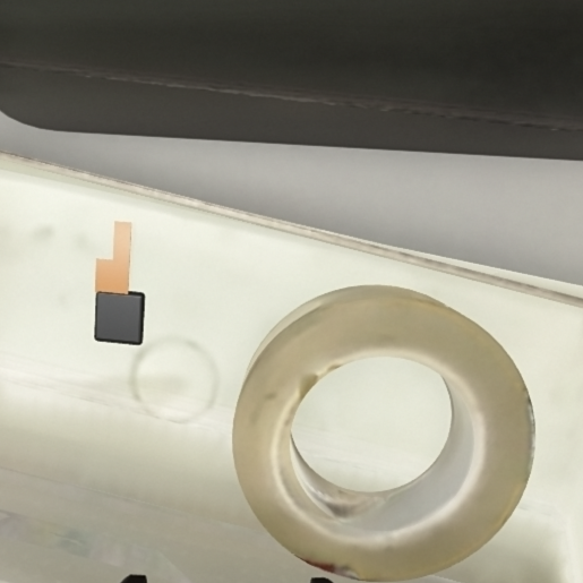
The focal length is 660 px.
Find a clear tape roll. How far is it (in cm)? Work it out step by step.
Location: (301, 506)
Edges: (241, 388), (527, 483)
Apparent size = √((527 - 241)² + (483 - 388)²) = 301 px
True size ≈ 6.3 cm
Depth = focal length × true size / apparent size = 660 × 6.3 / 301 = 13.8 cm
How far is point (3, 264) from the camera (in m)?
0.160
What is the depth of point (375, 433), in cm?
16.0
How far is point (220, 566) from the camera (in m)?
0.157
